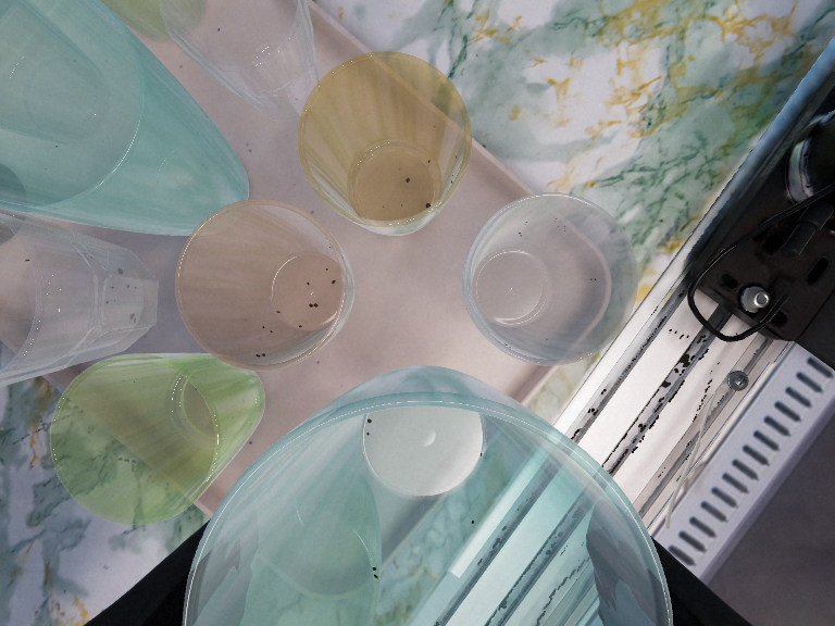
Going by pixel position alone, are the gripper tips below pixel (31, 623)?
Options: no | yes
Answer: no
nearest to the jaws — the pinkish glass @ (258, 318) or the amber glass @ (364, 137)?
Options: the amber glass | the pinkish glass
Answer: the pinkish glass
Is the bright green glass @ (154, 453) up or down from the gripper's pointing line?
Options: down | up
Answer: down
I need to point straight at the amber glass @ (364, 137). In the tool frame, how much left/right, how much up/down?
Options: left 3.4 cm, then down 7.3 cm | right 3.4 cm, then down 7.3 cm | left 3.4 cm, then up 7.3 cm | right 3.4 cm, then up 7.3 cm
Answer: left 3.4 cm, then up 7.3 cm
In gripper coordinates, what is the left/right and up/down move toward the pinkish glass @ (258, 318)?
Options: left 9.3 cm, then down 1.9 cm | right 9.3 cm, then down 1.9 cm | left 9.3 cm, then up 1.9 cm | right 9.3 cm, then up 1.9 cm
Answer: left 9.3 cm, then down 1.9 cm
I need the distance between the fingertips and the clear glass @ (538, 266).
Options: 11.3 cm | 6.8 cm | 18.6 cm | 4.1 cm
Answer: 18.6 cm
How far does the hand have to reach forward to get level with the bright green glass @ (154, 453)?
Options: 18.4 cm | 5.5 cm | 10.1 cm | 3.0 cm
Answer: 10.1 cm
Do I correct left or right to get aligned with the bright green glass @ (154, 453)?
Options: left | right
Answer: left
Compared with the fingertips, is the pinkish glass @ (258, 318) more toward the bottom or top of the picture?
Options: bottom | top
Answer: top
